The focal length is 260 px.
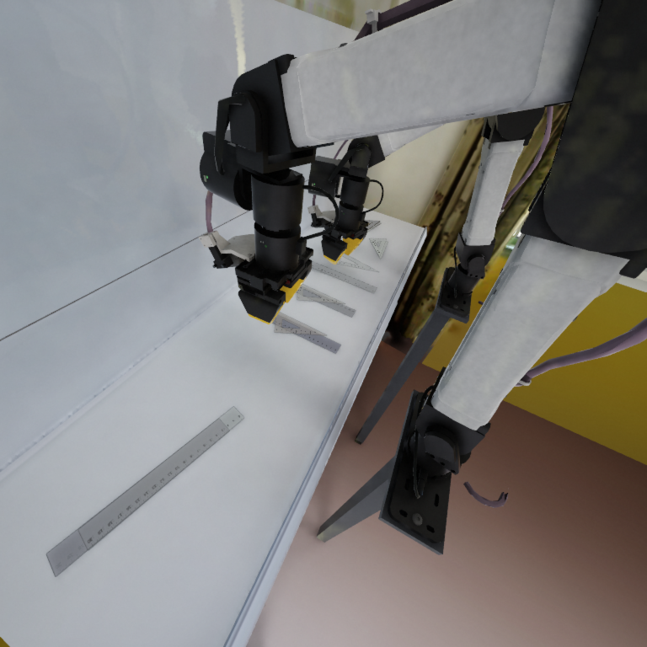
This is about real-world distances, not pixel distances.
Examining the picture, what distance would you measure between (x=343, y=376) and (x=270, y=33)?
589mm

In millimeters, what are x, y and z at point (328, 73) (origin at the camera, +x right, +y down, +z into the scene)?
(3, -173, 183)

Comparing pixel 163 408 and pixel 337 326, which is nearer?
pixel 163 408

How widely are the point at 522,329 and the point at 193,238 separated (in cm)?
48.3

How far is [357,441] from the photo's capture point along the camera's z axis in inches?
58.03

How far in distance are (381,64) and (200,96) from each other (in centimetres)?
32.9

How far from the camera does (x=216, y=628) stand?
26.6cm

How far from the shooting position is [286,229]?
0.985 ft

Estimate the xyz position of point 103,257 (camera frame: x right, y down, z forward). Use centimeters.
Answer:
(-28.4, -8.5, 33.9)

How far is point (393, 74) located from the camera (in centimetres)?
16.4

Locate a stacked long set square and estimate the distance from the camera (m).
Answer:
(279, 325), 0.553 m

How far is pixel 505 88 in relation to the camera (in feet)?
0.450

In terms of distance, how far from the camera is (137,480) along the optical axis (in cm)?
34.0

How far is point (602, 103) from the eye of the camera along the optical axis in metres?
0.111

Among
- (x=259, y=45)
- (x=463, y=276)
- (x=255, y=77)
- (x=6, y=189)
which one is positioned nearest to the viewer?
(x=255, y=77)

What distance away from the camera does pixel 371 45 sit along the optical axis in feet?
0.535

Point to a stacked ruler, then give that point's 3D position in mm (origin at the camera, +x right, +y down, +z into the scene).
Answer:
[108, 521], at (-250, 230, 307)

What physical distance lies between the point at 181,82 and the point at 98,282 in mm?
280
